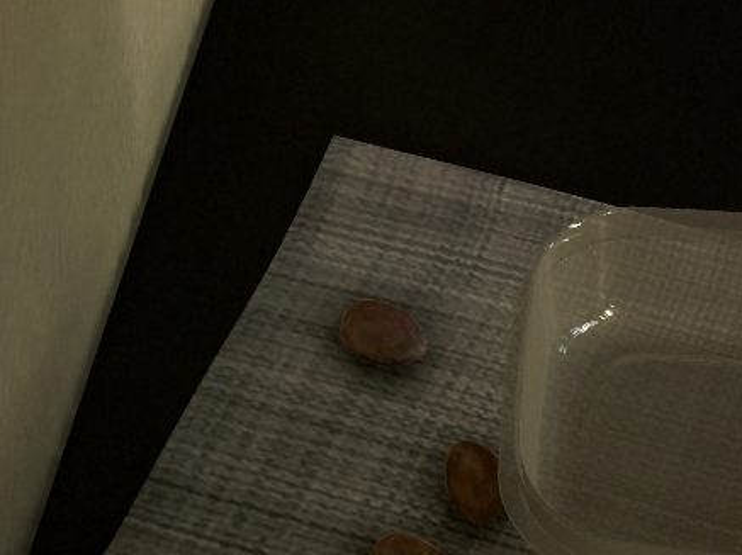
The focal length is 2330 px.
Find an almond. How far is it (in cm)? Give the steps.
Location: (369, 325)
Opposite edges: (343, 317), (424, 353)
Size in the image = √((424 - 343)² + (353 - 317)²) = 89 px
Actual size ≈ 2.0 cm
Depth = focal length · actual size / size in the image = 2330 · 2.0 / 89 = 52.4 cm
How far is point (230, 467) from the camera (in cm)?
49.4
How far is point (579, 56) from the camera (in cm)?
58.1
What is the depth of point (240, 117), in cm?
56.4
